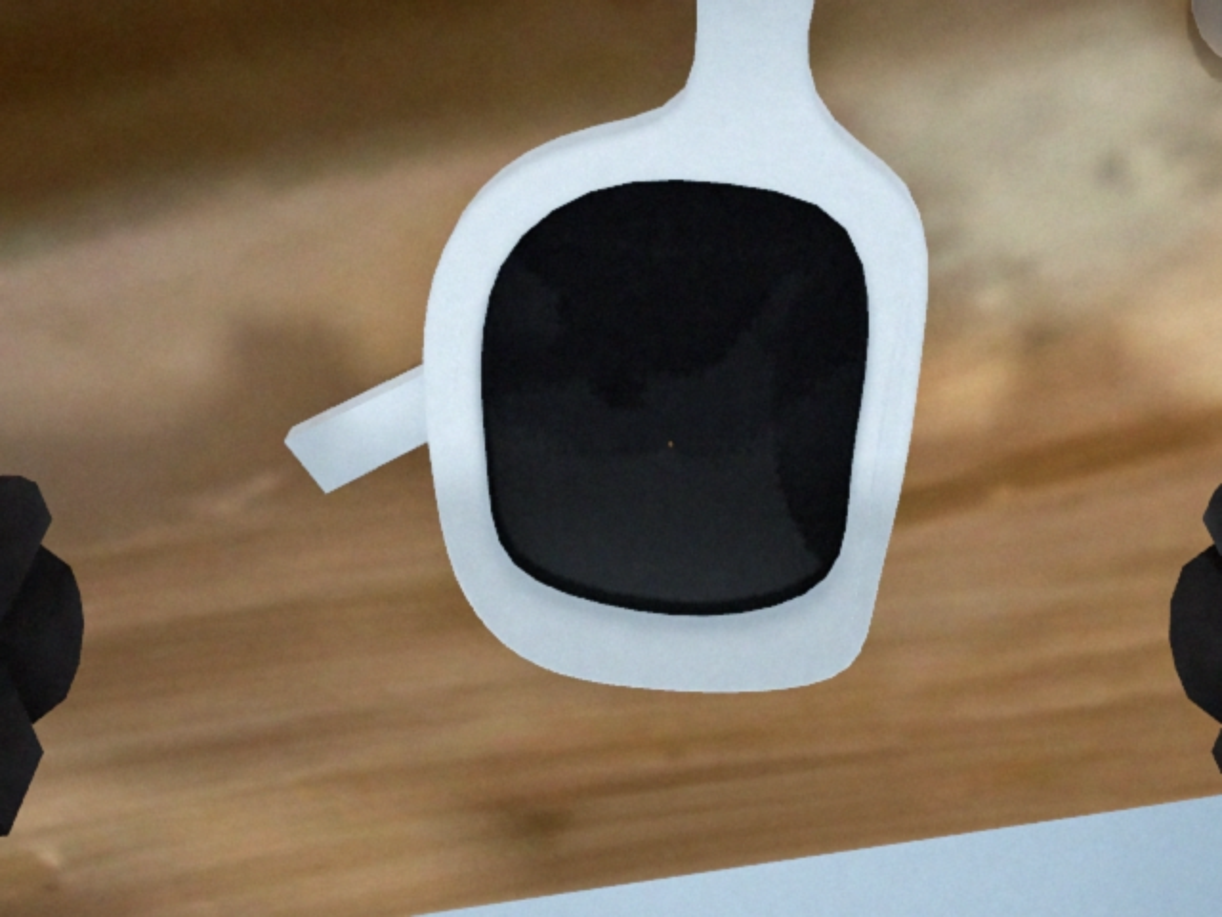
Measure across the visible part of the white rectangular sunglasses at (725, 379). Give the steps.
Physical span ~ 5.3 cm
Edge pixels: (490, 179), (893, 522)
Apparent span = sqrt((893 - 490)**2 + (522 - 179)**2) = 529 px
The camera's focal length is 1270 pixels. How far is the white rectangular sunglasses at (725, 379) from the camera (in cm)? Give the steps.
Distance = focal length * physical span / apparent span = 1270 * 5.3 / 529 = 12.7 cm
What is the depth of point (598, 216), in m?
0.12
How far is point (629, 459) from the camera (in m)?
0.13
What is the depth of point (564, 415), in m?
0.13
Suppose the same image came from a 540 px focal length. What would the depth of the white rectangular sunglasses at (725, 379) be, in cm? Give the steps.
Distance = focal length * physical span / apparent span = 540 * 5.3 / 529 = 5.4 cm
